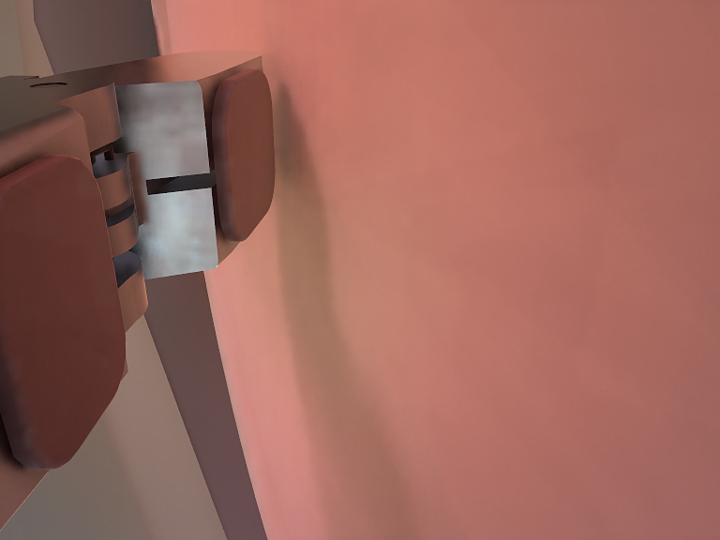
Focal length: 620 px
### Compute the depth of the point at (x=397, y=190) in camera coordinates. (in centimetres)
9.1 cm

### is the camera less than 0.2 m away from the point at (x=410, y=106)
Yes

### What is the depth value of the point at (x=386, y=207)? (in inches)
3.8 in

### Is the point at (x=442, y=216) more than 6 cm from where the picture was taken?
Yes

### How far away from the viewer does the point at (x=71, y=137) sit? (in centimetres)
6.6 cm

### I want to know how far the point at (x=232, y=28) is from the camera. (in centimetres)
18.2 cm

